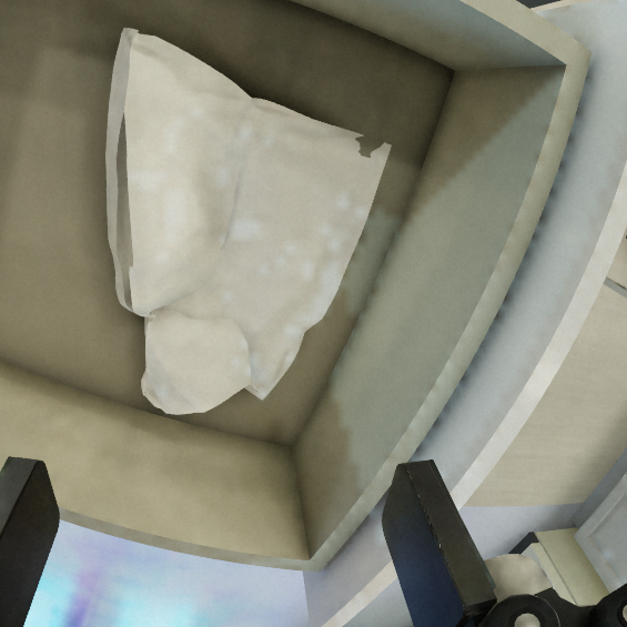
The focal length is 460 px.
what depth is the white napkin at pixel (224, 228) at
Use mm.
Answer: 229mm.
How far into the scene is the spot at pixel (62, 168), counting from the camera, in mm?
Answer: 202mm.
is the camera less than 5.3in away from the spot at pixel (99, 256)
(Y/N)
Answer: N.
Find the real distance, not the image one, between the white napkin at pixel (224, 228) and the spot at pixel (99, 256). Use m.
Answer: 0.071m.
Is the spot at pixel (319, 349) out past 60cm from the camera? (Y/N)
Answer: N.
